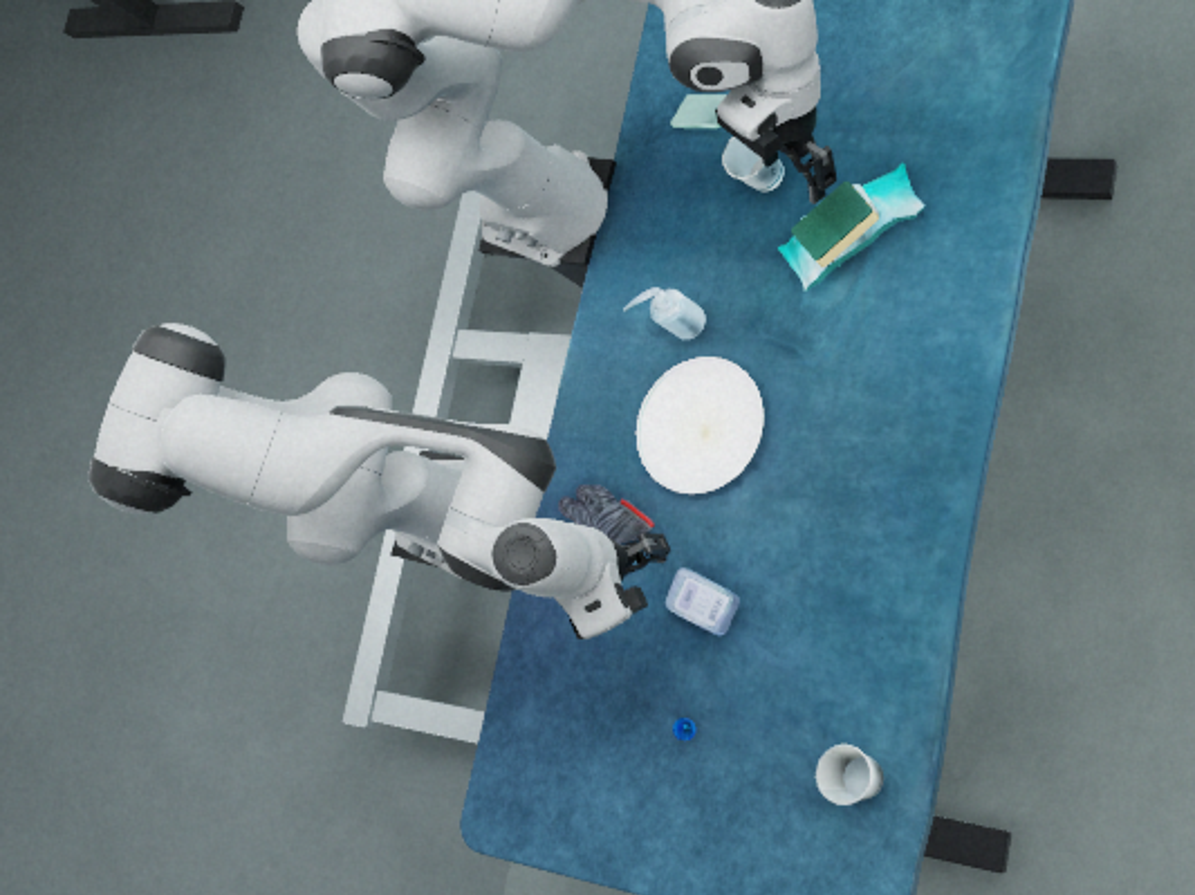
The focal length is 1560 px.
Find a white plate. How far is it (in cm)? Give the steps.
Pixel: (714, 445)
Edge pixels: (650, 474), (748, 375)
Size in pixels = √((748 − 650)² + (474 − 375)²) = 139 px
Actual size ≈ 20.0 cm
Depth = focal length × actual size / size in pixels = 1560 × 20.0 / 139 = 224.5 cm
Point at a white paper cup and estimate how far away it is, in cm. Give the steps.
Pixel: (859, 777)
Edge pixels: (816, 774), (882, 774)
Size in pixels = 882 − 816 = 66 px
Actual size ≈ 8.4 cm
Depth = focal length × actual size / size in pixels = 1560 × 8.4 / 66 = 198.5 cm
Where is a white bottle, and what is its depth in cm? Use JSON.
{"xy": [678, 324], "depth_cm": 222.6}
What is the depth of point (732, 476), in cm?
217.9
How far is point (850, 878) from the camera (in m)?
1.986
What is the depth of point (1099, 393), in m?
2.742
